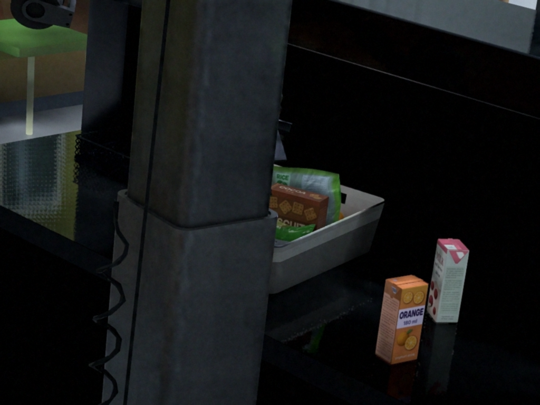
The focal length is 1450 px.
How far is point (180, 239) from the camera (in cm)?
168.7
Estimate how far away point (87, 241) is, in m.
2.391
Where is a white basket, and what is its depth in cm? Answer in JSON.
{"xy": [313, 254], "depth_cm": 232.0}
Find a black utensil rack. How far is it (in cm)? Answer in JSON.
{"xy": [111, 159], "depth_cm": 277.4}
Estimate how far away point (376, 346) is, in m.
2.088
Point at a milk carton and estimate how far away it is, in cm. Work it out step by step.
Pixel: (448, 250)
Edges: (441, 322), (454, 238)
Span in the image = √((454 − 441)² + (322 − 238)²) = 85 px
Real span ≈ 12.9 cm
Distance from the camera = focal length × real span / span in the image = 1450 × 12.9 / 85 = 220.1 cm
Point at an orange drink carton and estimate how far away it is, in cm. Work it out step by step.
Pixel: (405, 308)
Edges: (395, 363), (408, 275)
Span in the image = √((408 − 395)² + (363 − 275)²) = 89 px
Real span ≈ 12.7 cm
Distance from the camera = focal length × real span / span in the image = 1450 × 12.7 / 89 = 206.9 cm
